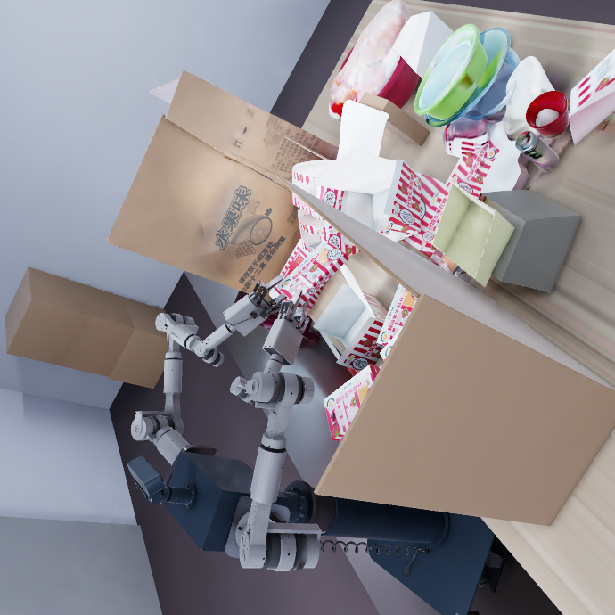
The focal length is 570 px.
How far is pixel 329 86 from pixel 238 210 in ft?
3.151

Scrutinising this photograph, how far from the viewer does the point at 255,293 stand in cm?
171.2

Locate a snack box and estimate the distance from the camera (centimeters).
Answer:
[327, 253], 167.8 centimeters

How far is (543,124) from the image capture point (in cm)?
167.5

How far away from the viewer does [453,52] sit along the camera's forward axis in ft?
5.749

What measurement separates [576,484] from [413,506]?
0.521 m

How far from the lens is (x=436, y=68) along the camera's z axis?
5.857ft

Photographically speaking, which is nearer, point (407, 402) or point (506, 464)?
point (407, 402)

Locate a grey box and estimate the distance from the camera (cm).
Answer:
[529,266], 152.6 cm

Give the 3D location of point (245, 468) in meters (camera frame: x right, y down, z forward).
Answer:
(-0.186, 0.484, 1.716)

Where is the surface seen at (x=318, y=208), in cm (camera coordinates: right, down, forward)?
(2.4, -21.1, 121.4)

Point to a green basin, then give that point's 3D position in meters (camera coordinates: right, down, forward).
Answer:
(453,96), at (0.434, -0.628, 1.704)

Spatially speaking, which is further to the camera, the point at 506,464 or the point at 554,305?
the point at 554,305

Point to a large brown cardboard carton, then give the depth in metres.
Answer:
[530, 410], 1.139 metres

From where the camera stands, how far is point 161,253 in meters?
2.206

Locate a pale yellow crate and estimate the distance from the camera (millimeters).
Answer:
[471, 236], 1625 millimeters

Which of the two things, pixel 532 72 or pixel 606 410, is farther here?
pixel 532 72

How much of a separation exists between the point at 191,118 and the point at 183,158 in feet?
0.475

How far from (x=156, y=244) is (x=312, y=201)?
1096 mm

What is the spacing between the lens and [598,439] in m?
1.315

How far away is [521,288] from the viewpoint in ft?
5.361

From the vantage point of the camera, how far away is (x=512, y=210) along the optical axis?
1576 mm
